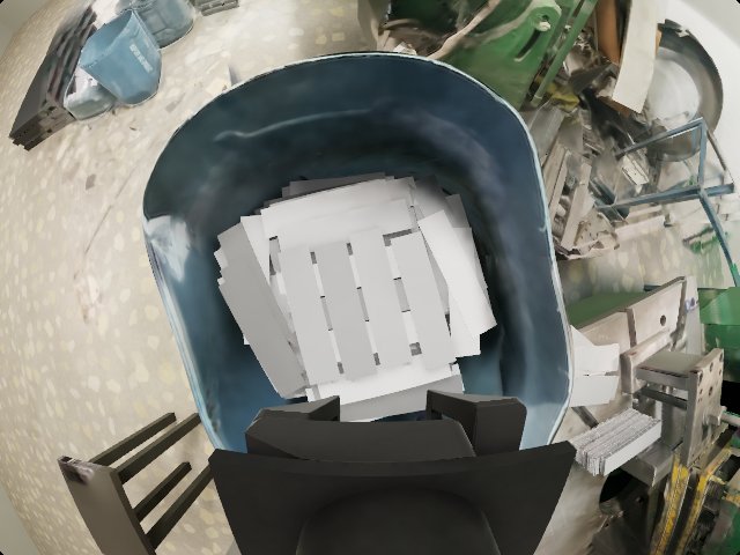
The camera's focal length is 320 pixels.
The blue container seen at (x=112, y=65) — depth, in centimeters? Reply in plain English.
Judging by eye, the blue container seen at (x=112, y=65) is 88.0 cm from the camera.
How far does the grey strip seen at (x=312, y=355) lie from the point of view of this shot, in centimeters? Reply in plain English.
The camera depth at the grey strip seen at (x=312, y=355) is 33.8 cm.
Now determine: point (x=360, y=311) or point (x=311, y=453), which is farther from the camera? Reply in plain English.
Out of point (x=360, y=311) and point (x=311, y=453), the one further from the camera is point (x=360, y=311).
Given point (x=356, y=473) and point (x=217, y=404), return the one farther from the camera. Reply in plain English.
Of point (x=356, y=473) and point (x=217, y=404), the one sitting further away is point (x=217, y=404).
